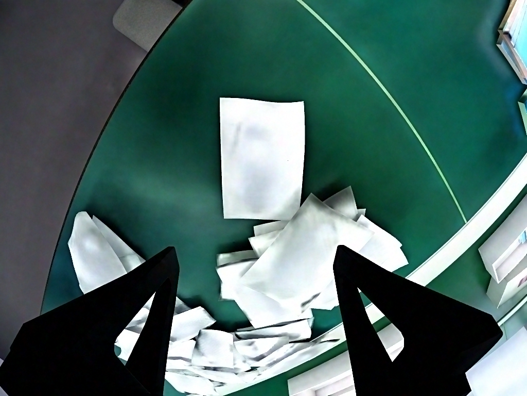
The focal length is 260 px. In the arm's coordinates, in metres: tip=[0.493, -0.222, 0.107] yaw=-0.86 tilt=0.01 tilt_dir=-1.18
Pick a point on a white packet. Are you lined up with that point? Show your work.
White packet: at (257, 187)
Going straight down, the gripper lands at: (254, 188)
Error right in the image ≈ 0.003 m
Error up in the image ≈ 0.002 m
Image right, in the arm's axes = (cos(yaw), sin(yaw)) = (cos(-0.86), sin(-0.86)) = (0.652, -0.758)
Image up, in the arm's axes = (-sin(yaw), cos(yaw)) = (0.758, 0.652)
Move = error right · image right + error up · image up = 0.003 · (0.652, -0.758) + 0.002 · (0.758, 0.652) = (0.003, -0.001) m
New position = tip + move = (0.493, -0.222) + (0.003, -0.001) = (0.496, -0.223) m
Distance to move = √(0.003² + (-0.001)²) = 0.003 m
Lined up (within 0.02 m)? 0.003 < 0.02, so yes
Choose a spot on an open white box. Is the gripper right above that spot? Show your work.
Open white box: at (502, 257)
Going straight down, the gripper lands at: (254, 188)
Error right in the image ≈ 0.325 m
Error up in the image ≈ -0.099 m
Image right, in the arm's axes = (cos(yaw), sin(yaw)) = (cos(-0.86), sin(-0.86)) = (0.652, -0.758)
Image up, in the arm's axes = (-sin(yaw), cos(yaw)) = (0.758, 0.652)
Move = error right · image right + error up · image up = 0.325 · (0.652, -0.758) + (-0.099) · (0.758, 0.652) = (0.137, -0.311) m
New position = tip + move = (0.493, -0.222) + (0.137, -0.311) = (0.630, -0.533) m
Distance to move = √(0.137² + (-0.311)²) = 0.340 m
Lined up (within 0.02 m)? 0.340 ≥ 0.02, so no
